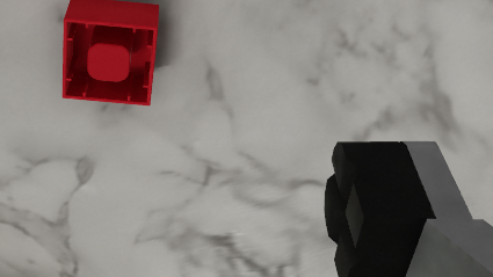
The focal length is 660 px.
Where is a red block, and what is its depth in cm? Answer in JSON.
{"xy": [106, 65], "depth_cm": 23.0}
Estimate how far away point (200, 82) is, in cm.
26.1
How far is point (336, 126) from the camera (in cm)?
27.1
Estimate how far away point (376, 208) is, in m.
0.09
